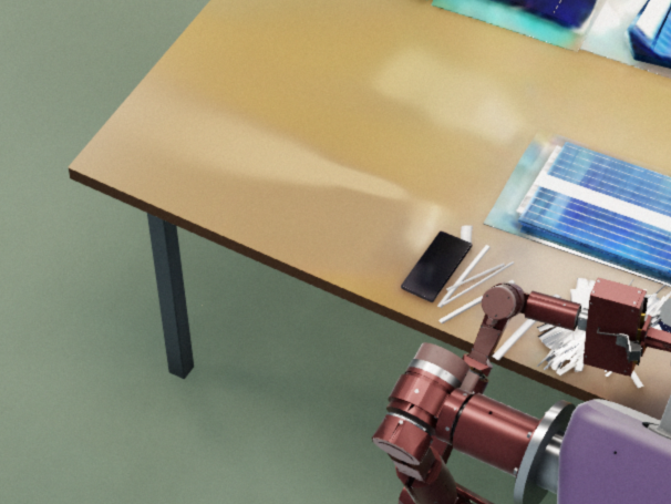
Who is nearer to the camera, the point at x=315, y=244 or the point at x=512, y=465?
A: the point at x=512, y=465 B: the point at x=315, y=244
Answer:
A
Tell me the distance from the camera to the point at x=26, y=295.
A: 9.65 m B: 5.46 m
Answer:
B
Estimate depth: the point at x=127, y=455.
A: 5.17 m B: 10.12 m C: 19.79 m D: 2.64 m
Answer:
A
